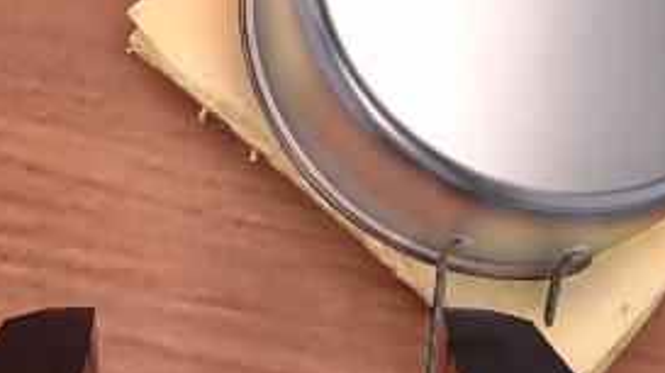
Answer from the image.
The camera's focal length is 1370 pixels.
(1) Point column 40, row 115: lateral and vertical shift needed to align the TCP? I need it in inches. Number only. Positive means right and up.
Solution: -1.6, 0.1
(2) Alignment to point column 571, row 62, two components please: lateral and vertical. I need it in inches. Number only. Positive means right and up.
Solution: 1.9, 0.8
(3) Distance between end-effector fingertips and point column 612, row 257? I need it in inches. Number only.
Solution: 3.5
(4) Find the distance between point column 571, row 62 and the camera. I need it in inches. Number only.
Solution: 8.6
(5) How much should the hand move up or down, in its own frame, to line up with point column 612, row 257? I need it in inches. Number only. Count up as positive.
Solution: -0.7
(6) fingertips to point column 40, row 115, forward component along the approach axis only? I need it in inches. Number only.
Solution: 3.1
